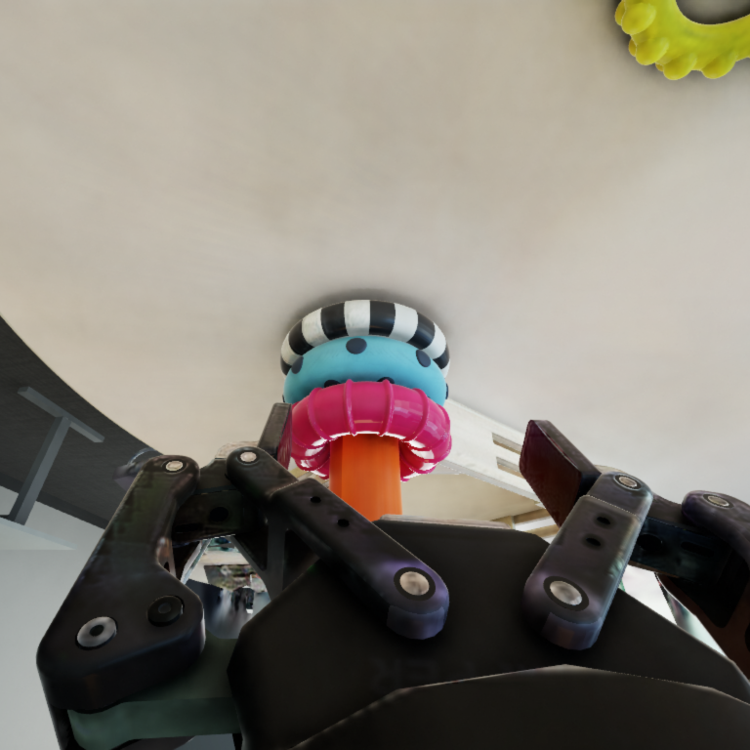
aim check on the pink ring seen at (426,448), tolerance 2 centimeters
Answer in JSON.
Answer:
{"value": false}
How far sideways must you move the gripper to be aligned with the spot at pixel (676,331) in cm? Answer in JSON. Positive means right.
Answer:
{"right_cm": 17}
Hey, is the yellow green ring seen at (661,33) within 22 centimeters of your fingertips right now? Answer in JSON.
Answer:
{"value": true}
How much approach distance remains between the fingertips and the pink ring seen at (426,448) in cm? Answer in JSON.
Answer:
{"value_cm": 4}
